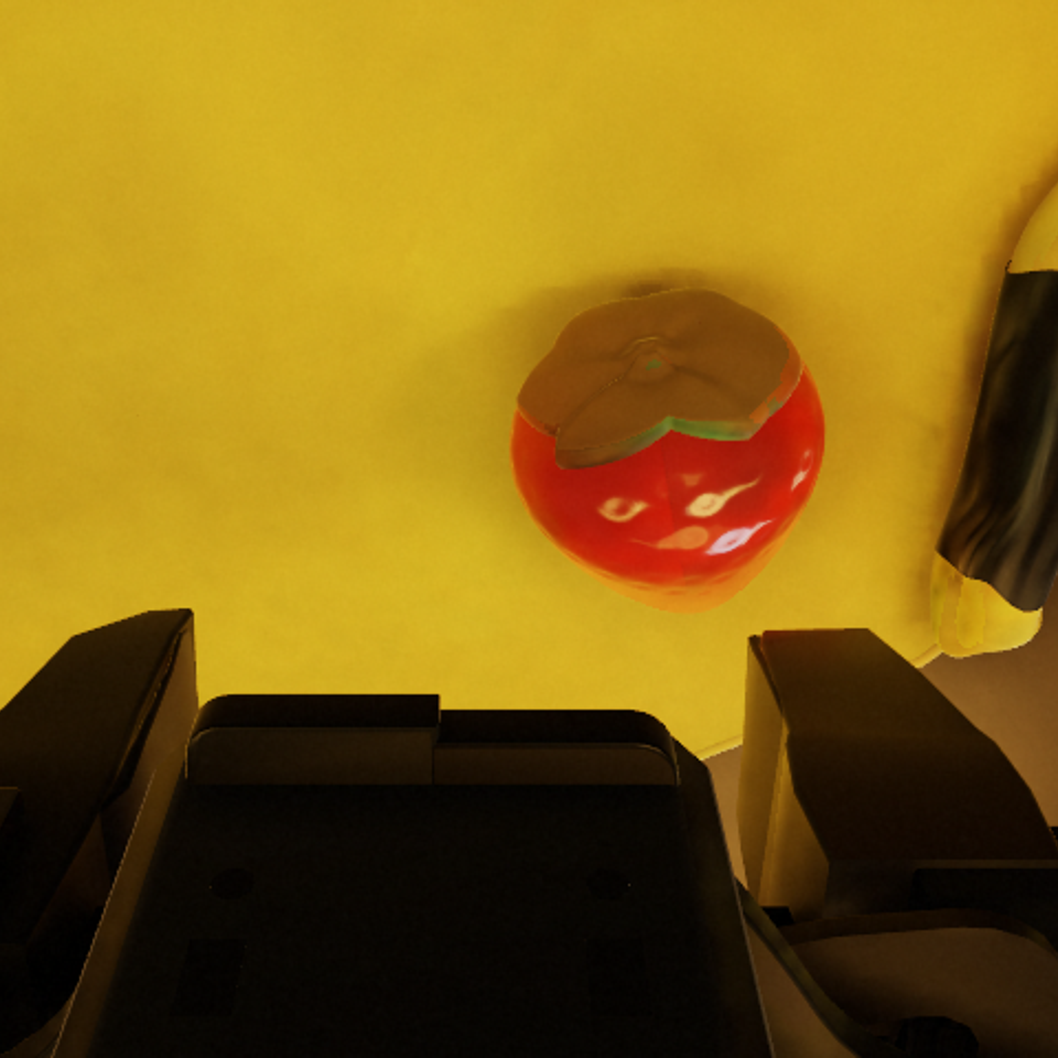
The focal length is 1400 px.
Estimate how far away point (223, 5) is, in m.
0.18
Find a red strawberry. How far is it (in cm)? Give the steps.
Position in the image: (693, 395)
Endpoints: (582, 569), (754, 310)
Apparent size = √((754 - 582)² + (569 - 310)²) = 311 px
True size ≈ 4.0 cm
Depth = focal length · true size / apparent size = 1400 · 4.0 / 311 = 18.0 cm
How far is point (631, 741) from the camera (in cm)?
6.6
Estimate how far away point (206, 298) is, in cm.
20.2
